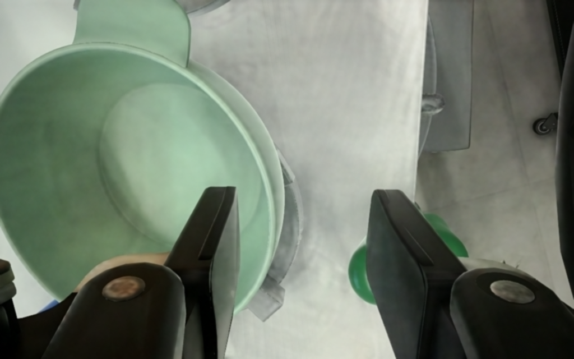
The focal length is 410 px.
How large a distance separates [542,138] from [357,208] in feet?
3.284

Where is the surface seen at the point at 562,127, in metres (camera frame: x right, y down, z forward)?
(0.040, -0.008, 0.060)

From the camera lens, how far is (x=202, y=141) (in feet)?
0.608

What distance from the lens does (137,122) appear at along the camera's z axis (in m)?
0.190

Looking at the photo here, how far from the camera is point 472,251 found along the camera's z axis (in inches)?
44.53

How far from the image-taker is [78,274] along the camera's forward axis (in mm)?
188

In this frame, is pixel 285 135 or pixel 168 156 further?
pixel 285 135

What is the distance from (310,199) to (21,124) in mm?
138

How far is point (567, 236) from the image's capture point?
0.219 feet

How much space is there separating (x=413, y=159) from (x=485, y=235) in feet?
3.384

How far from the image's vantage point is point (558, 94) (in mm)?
987

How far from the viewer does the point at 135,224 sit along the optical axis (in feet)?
0.689

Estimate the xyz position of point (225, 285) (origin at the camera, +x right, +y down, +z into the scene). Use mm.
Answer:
(-11, 18, 72)

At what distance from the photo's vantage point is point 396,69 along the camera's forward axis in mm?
198

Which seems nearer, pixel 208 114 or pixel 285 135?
pixel 208 114

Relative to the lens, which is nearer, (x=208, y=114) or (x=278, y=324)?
(x=208, y=114)

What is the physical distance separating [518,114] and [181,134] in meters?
1.041
